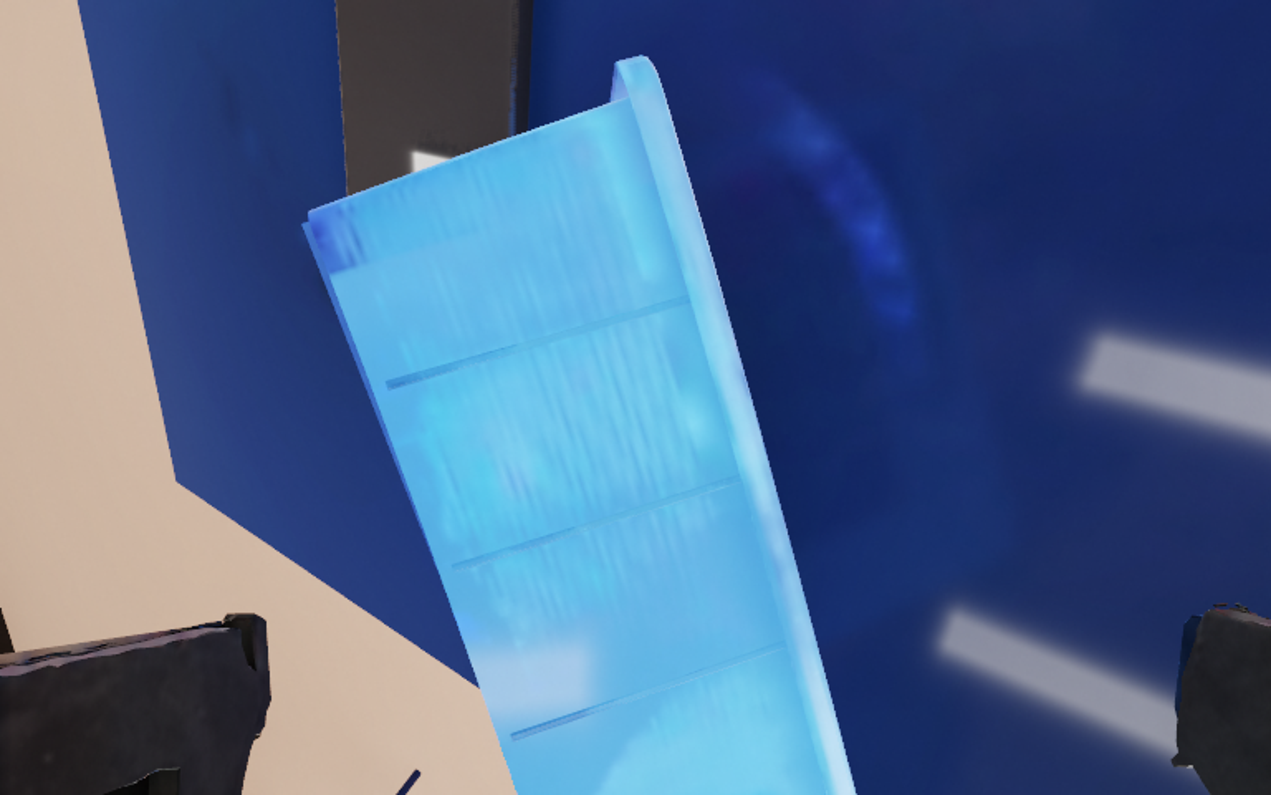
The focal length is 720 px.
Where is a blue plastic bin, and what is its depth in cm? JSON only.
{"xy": [581, 391], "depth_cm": 10.2}
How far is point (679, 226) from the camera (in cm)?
9.6
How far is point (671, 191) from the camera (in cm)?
9.5
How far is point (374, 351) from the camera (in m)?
0.10
